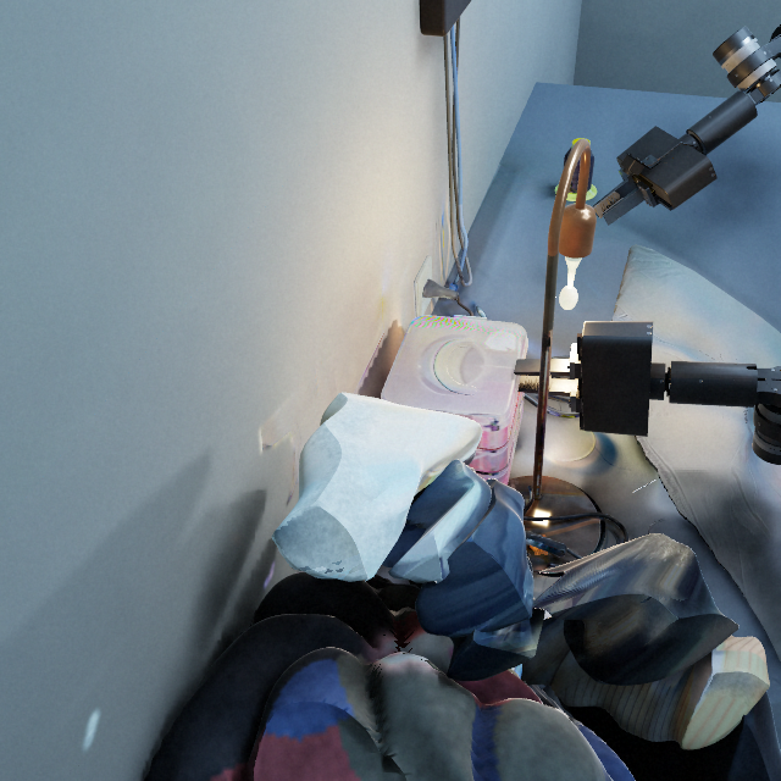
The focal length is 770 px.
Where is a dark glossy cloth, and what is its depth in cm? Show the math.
Pixel: (646, 629)
Endpoints: (568, 647), (699, 566)
Size in pixels = sqrt((699 - 568)**2 + (647 - 566)**2) = 154 px
Physical size ~ 12.7 cm
Distance from the camera = focal length * physical size / size in pixels = 770 * 12.7 / 154 = 63.5 cm
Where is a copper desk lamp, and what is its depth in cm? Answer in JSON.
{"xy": [572, 233], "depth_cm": 81.6}
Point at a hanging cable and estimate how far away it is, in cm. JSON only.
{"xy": [446, 44], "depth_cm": 97.7}
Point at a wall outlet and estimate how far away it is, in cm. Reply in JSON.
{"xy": [422, 278], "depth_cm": 111.5}
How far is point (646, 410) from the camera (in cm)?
87.7
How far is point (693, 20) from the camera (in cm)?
242.1
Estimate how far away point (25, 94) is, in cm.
36.4
